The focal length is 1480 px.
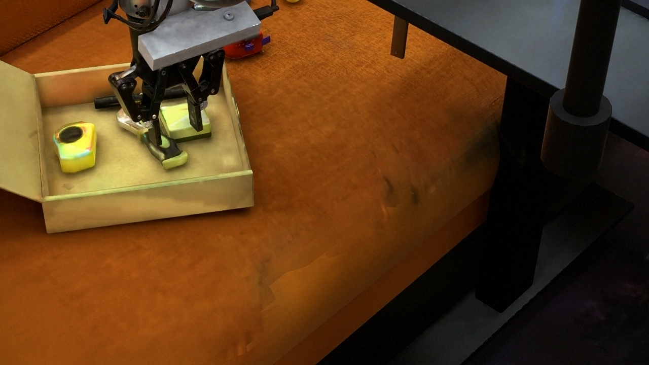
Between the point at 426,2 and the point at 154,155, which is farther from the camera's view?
the point at 154,155

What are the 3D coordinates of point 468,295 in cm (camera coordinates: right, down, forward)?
(21.0, 16.5, 216.2)

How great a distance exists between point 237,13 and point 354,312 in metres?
0.483

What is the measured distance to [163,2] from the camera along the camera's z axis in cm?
161.1

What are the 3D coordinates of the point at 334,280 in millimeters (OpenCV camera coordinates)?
(12, 117, 1771)

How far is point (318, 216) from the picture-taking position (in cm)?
176.3

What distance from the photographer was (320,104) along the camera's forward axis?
6.169 ft

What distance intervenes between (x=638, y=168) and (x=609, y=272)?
261 mm

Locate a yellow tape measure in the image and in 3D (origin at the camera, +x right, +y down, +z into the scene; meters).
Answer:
(68, 136), at (-0.308, -0.055, 1.781)

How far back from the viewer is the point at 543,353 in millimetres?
2167

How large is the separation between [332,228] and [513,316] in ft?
1.559

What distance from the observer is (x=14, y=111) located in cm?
175.3

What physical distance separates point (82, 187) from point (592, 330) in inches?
33.44

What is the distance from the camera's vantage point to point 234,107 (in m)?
1.784

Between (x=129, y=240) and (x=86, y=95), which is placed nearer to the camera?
(x=129, y=240)

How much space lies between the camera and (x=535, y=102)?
6.135 ft

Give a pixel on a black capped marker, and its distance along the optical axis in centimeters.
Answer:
(106, 103), 185.7 centimeters

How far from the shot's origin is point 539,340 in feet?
7.172

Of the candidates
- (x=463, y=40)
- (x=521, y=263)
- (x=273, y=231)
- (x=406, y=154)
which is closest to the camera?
(x=463, y=40)
